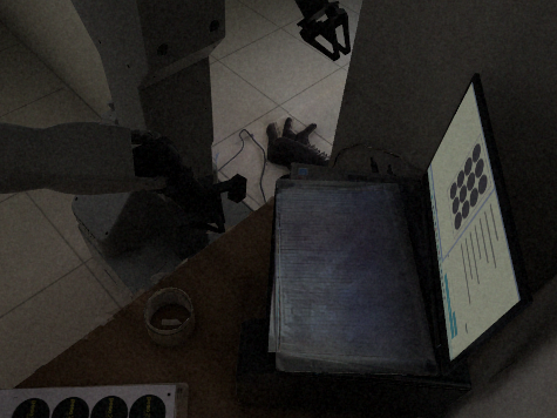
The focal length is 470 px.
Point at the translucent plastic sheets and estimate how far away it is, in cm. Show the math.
Position in the image: (340, 237)
Endpoints: (275, 277), (418, 277)
Size in the image = 418 − 275 = 143 px
Physical size ≈ 22.5 cm
Distance from the camera = focal length × physical size ÷ size in the image = 470 × 22.5 ÷ 143 = 74.0 cm
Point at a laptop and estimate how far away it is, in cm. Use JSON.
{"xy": [459, 173], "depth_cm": 68.8}
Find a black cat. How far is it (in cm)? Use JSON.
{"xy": [278, 150], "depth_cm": 206.6}
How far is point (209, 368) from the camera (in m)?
0.847
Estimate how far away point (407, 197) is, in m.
0.844
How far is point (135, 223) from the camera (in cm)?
151.9
